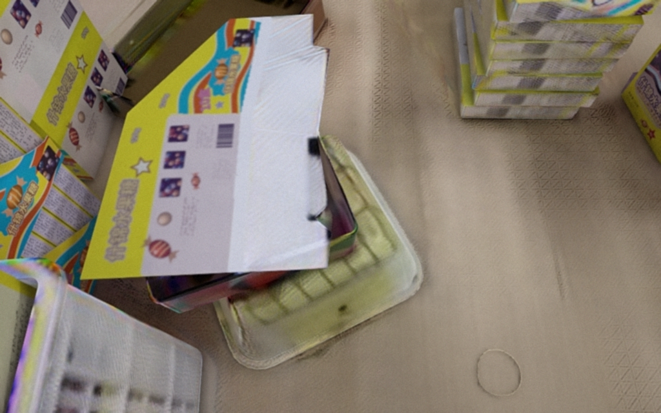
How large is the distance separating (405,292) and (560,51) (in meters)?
0.350

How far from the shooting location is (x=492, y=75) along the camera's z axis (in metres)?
0.585

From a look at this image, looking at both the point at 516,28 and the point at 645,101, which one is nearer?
the point at 516,28

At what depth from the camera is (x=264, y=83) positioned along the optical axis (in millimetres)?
530

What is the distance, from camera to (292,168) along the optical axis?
0.475 m

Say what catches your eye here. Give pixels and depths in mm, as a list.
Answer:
- flat display box [210,201]: 461 mm

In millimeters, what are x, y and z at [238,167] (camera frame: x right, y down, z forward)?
(-99, -42, 478)

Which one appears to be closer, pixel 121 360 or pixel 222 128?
pixel 121 360

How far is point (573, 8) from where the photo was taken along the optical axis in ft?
1.623

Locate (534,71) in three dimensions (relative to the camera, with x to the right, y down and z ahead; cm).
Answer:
(26.4, -17.5, 57.8)

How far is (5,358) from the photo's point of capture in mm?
248

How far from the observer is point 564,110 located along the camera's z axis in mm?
635

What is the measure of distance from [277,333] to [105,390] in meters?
0.199

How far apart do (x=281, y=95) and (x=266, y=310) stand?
245 millimetres

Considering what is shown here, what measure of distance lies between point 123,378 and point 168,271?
110mm

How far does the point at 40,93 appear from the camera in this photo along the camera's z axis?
53.8cm

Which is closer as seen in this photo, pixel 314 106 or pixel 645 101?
pixel 314 106

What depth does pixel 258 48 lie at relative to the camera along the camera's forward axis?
55.7cm
